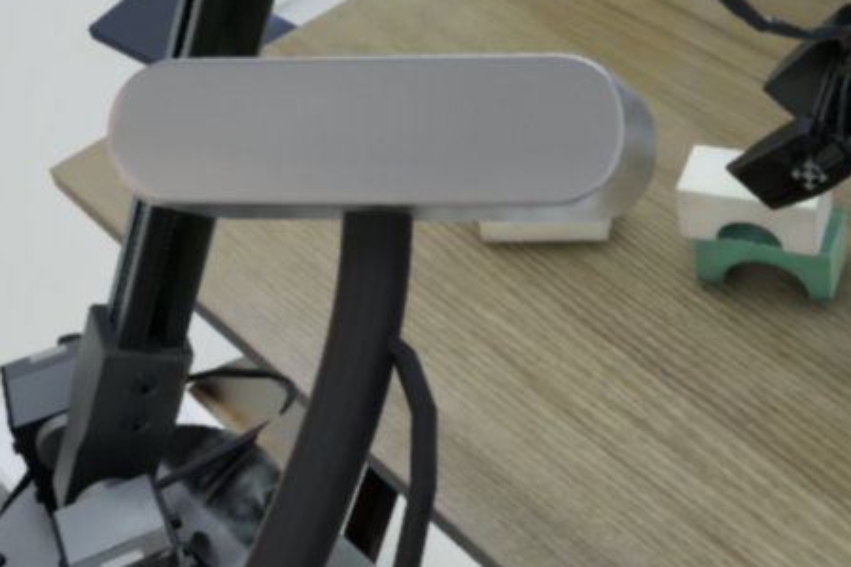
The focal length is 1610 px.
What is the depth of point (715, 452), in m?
0.647
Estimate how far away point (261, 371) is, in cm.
57.8
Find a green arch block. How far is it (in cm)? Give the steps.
Location: (713, 269)
Endpoints: (694, 255), (844, 255)
Span in the image = 844 - 694 = 150 px
Physical span: about 6.6 cm
Distance = focal length * physical span / span in the image = 1610 * 6.6 / 150 = 70.8 cm
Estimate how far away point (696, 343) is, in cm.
69.4
